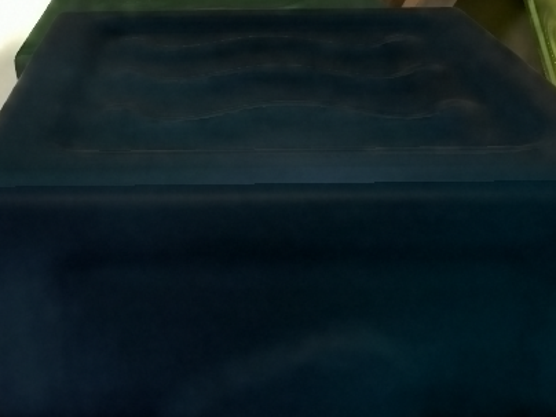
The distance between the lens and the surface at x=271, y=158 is 2.5 in.
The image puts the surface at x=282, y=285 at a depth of 2.6 in.
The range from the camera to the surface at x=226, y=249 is 2.5 in.
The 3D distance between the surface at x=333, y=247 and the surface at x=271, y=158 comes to 0.3 in.
